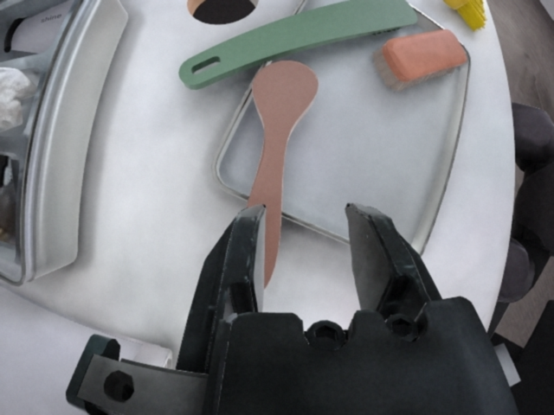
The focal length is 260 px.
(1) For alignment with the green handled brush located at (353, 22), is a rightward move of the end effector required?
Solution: Yes
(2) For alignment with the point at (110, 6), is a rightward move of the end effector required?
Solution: No
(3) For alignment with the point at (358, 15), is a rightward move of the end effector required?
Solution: Yes
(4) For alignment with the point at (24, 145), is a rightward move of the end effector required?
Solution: No
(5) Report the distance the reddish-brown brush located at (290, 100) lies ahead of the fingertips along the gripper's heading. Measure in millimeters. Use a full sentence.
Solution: In the gripper's forward direction, the gap from the tips to the reddish-brown brush located at (290, 100) measures 58 millimeters.
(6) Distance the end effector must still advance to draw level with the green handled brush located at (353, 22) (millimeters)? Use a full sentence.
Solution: The approach-axis offset between the TCP and the green handled brush located at (353, 22) is 107 millimeters.
